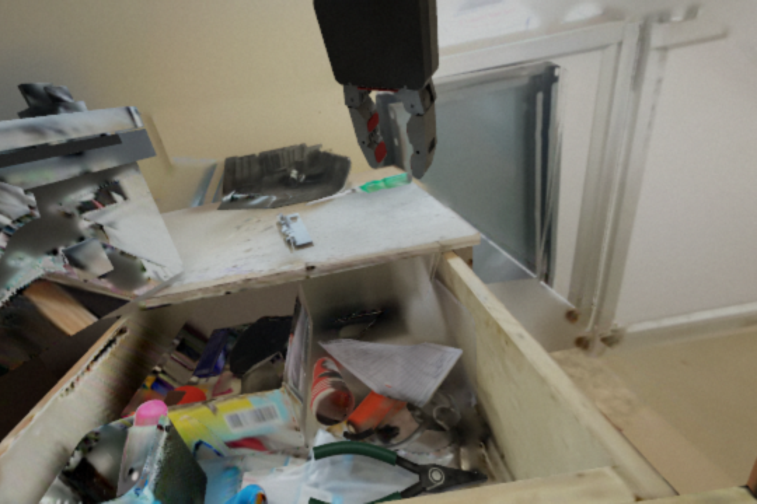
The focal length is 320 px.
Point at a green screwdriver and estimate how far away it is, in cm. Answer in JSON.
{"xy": [397, 178], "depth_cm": 58.5}
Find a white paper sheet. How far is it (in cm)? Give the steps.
Pixel: (428, 371)
Endpoints: (332, 356), (444, 379)
Size in pixels = √((444 − 332)² + (379 − 356)²) = 114 px
True size ≈ 14.1 cm
Depth = focal length × true size / size in pixels = 320 × 14.1 / 114 = 39.6 cm
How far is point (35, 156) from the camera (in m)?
0.27
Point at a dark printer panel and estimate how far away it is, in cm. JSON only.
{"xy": [269, 184], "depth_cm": 76.6}
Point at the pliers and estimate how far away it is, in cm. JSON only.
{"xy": [442, 478], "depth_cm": 26.8}
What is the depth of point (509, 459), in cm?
28.1
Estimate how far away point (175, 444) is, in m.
0.29
